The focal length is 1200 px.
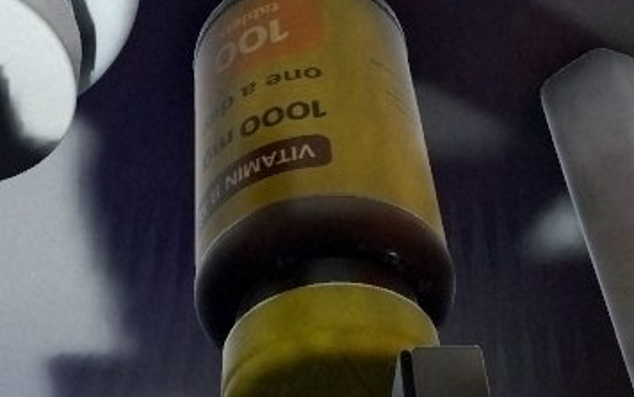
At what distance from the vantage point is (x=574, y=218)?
1.098 ft

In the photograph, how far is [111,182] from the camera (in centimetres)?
31.2

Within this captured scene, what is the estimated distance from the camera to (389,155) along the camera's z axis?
0.229 metres

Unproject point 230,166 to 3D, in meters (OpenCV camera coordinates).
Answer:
(-0.017, -0.006, 0.231)

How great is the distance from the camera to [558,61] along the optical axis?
296 millimetres

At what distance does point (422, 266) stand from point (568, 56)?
0.322 feet

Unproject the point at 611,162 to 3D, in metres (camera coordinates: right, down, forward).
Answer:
(0.064, -0.008, 0.267)

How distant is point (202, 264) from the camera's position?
223 mm

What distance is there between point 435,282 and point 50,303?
15.6 centimetres

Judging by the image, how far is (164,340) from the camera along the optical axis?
358 mm

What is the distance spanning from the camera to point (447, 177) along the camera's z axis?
320 millimetres

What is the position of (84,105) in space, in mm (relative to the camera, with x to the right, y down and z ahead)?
(-58, -23, 294)

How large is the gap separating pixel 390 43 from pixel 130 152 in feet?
0.262

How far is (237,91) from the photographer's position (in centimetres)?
24.5

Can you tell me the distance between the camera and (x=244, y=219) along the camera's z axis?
21.7 centimetres
